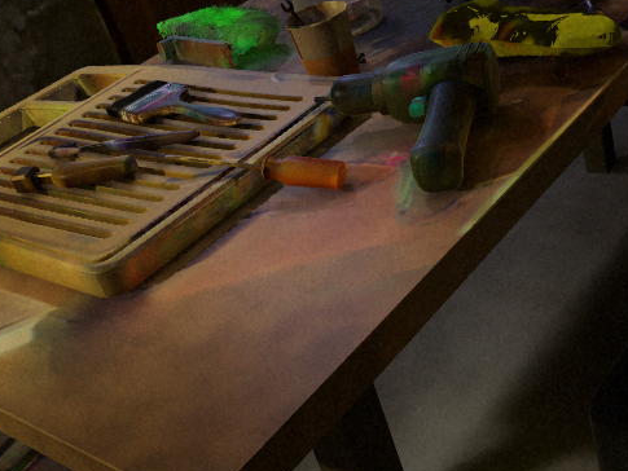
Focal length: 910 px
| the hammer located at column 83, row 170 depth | 89.7 centimetres. |
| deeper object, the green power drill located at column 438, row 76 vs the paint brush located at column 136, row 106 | The paint brush. |
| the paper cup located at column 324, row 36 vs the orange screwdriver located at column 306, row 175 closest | The orange screwdriver. |
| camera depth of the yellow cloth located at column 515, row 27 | 89.3 centimetres. |
